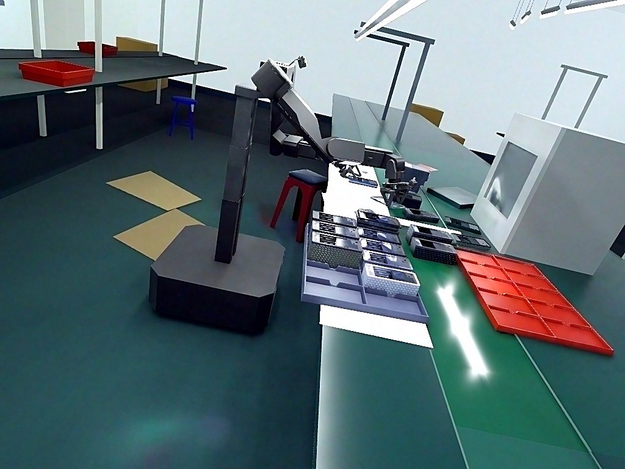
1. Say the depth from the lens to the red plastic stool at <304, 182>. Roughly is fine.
2.9 m.
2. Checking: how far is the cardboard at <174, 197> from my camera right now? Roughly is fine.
3.3 m.
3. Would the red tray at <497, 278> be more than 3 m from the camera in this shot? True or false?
False.
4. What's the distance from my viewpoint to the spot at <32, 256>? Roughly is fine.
2.2 m.
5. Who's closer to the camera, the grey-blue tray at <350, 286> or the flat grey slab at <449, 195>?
The grey-blue tray.
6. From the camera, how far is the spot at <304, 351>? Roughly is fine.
2.0 m.
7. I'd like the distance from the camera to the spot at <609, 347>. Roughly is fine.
1.2 m.
